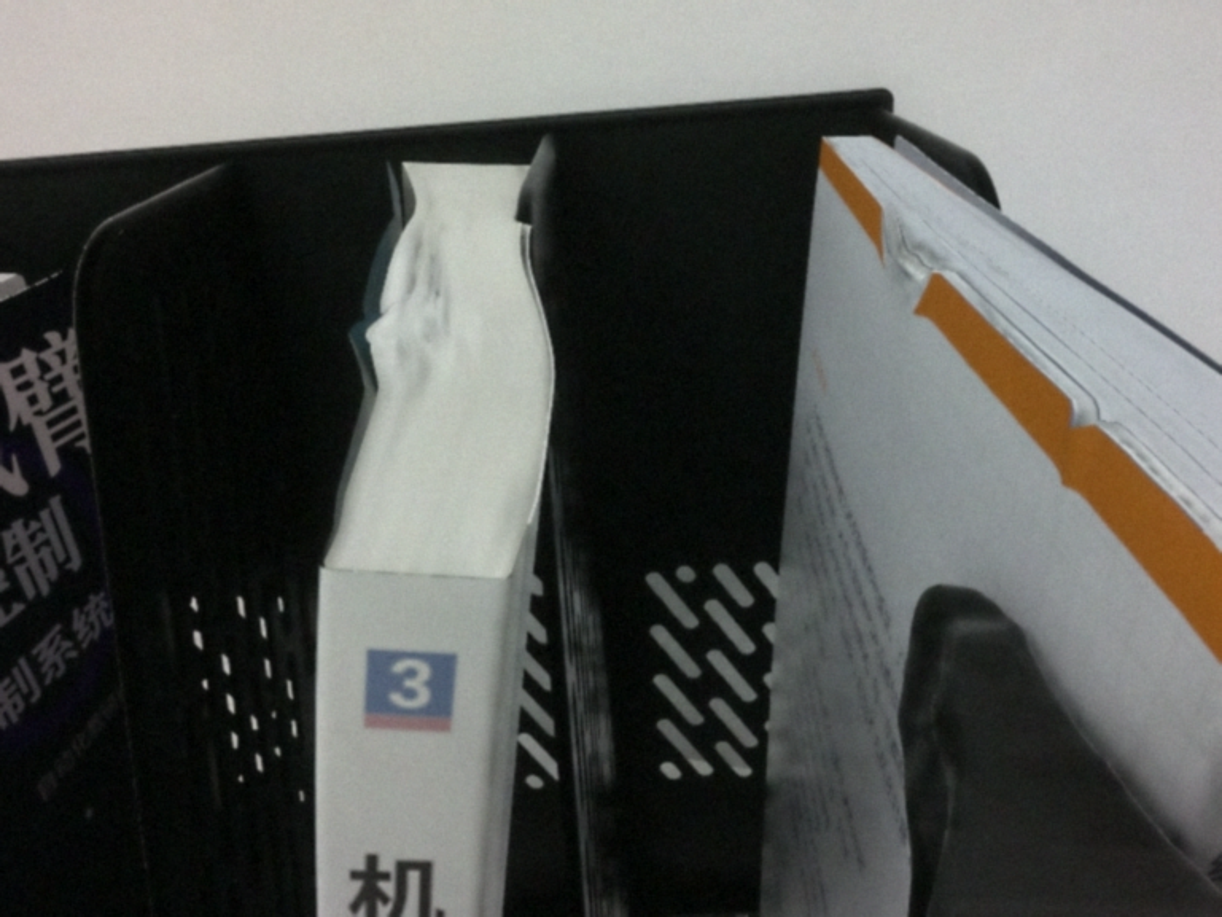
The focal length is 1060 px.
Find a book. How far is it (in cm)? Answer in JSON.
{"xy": [444, 421], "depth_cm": 10.7}
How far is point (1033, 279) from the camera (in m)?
0.131
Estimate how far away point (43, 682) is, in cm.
24.6
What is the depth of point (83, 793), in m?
0.255
